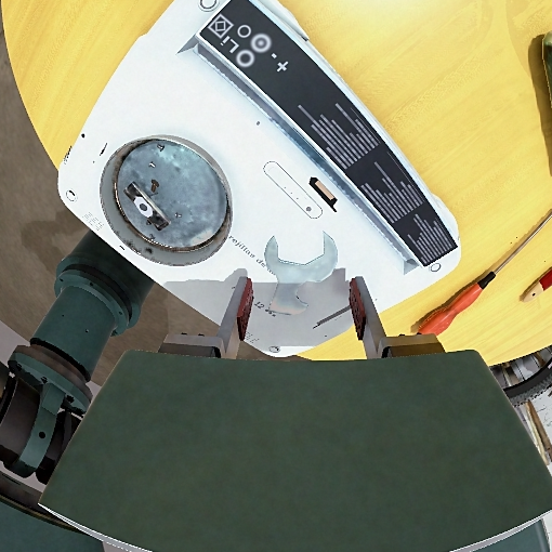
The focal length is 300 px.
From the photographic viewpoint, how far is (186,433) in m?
0.080

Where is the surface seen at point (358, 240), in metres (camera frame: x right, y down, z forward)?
(0.055, -0.023, 0.193)

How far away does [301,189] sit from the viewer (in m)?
0.172

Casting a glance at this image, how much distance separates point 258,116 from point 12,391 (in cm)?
42.8

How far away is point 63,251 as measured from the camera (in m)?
1.265

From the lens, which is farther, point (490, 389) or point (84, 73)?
point (84, 73)

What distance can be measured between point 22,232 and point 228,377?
175.1 centimetres

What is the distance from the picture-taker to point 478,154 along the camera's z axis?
16.8 centimetres

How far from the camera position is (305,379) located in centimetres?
9.9

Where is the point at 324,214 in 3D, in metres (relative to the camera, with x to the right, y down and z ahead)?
(0.030, -0.038, 0.182)

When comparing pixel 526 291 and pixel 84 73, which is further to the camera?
pixel 526 291

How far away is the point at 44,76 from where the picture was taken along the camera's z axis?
144 mm

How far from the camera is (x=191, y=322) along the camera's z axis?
4.964 feet

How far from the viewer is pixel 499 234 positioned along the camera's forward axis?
21.0cm

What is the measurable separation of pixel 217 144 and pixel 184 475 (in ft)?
0.508

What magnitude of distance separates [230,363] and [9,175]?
1.609m

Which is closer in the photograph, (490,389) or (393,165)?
(490,389)
